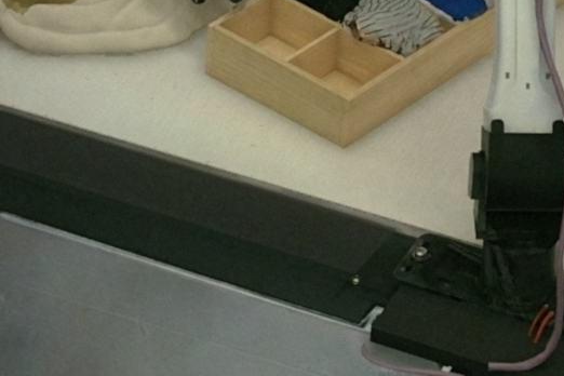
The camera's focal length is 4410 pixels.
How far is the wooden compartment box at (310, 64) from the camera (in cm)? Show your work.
Real size: about 21.4 cm
Opposite edges: (206, 54), (449, 79)
Size in pixels = sqrt((449 - 206)^2 + (79 - 54)^2) = 244 px
Depth = focal length * real size / size in pixels = 4410 * 21.4 / 244 = 386.8 cm
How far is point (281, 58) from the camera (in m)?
3.797
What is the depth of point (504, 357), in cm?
354.9
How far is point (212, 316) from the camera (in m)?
3.589
